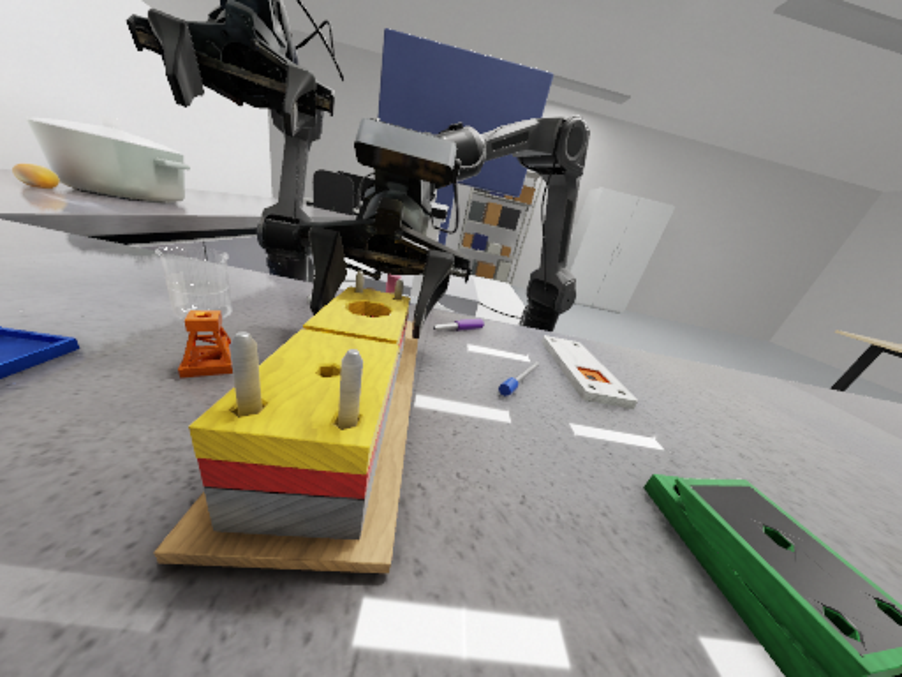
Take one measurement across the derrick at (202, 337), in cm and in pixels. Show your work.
True size ≈ 4.6 cm
Edges: (201, 310), (205, 375)
Size in the image = √((205 - 201)² + (375 - 310)²) = 65 px
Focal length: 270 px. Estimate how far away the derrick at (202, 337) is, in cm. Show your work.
Distance from the camera = focal length · true size / size in the image = 270 · 4.6 / 65 = 19.1 cm
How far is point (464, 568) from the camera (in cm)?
12.1
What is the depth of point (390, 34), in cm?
76.4
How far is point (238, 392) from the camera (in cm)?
9.0
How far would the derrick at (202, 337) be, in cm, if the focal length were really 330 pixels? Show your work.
Distance from the camera = focal length · true size / size in the image = 330 · 4.6 / 65 = 23.4 cm
